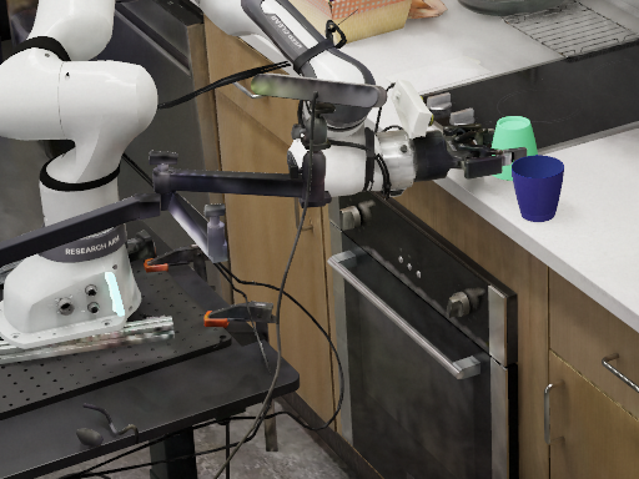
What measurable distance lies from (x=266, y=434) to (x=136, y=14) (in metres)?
1.37

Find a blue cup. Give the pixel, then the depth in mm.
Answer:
(544,183), 2863 mm

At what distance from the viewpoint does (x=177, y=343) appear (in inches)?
114.11

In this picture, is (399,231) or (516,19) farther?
(516,19)

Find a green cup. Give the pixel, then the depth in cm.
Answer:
[516,136], 297.3 cm

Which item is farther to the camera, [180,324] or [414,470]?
[414,470]

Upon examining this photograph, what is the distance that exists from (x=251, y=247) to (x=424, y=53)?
67.3 centimetres

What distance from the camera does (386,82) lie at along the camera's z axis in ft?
11.14

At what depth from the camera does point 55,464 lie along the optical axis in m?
2.67

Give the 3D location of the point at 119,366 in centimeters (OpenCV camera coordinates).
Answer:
(-28.9, 18.3, 285.3)

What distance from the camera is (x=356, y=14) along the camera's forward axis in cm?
353.1

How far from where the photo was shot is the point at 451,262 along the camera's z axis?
3122 millimetres

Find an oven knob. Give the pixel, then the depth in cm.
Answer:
[462, 304], 309.3 cm

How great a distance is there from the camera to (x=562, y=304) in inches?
113.57

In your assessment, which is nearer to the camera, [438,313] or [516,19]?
[438,313]

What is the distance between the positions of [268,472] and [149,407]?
117.3 centimetres

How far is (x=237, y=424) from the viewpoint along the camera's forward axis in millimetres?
4073

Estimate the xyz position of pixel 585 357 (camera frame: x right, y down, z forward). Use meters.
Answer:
(0.386, 0.171, 2.862)

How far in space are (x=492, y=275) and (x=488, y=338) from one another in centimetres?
10.1

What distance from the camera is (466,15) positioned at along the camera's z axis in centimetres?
364.9
